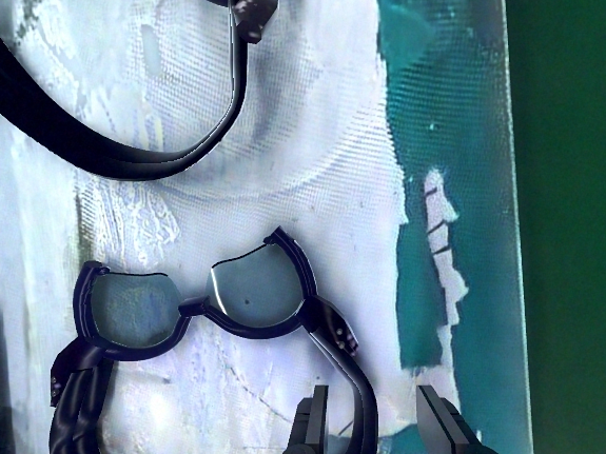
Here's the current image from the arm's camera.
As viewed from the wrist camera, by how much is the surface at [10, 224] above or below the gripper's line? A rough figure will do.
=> Up 4 in.
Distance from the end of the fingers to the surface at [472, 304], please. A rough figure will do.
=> 3 in.
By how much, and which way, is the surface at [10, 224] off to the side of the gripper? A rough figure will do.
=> Left 8 in.
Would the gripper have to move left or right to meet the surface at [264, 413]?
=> Left.
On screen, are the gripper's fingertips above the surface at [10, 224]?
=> No.
